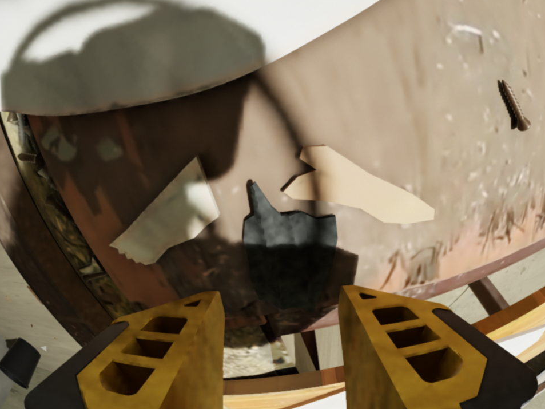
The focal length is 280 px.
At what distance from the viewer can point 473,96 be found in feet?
0.22

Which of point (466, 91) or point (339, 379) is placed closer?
point (466, 91)

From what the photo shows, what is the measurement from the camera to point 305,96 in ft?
0.23

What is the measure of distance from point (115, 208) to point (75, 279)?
2.11 inches

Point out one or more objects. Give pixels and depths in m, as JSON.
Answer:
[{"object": "wood scrap", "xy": [347, 182], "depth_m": 0.079}, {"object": "screw", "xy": [525, 124], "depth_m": 0.064}, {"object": "pale scrap chip", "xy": [174, 212], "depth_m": 0.083}]

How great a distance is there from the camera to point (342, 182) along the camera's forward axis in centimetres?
7.8

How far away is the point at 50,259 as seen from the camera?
93mm

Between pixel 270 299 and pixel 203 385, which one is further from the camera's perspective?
pixel 270 299

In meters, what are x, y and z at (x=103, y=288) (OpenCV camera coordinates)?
(-0.081, 0.040, 0.111)

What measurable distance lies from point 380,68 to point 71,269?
0.15m

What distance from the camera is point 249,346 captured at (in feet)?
0.41

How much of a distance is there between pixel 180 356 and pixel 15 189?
0.10m

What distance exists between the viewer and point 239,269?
9.7 centimetres

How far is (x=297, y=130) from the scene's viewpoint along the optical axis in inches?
2.92

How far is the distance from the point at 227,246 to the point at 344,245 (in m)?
0.04

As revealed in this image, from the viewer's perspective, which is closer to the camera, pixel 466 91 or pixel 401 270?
pixel 466 91

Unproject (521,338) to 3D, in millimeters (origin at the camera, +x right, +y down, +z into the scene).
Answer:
(159, 88, 110)

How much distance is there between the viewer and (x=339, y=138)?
7.5cm
